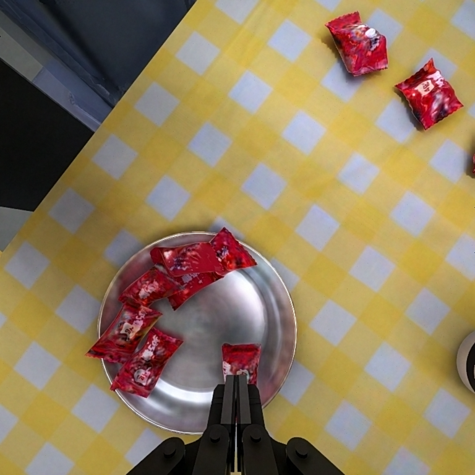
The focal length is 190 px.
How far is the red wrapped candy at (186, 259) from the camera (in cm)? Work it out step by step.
True size ≈ 1.9 cm
Edges: (185, 244), (188, 273)
Apparent size = √((188 - 185)² + (273 - 244)²) = 29 px
Depth = focal length · true size / apparent size = 190 · 1.9 / 29 = 12.4 cm
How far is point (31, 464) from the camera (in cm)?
14.4
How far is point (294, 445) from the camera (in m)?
0.08
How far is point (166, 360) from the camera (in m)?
0.14
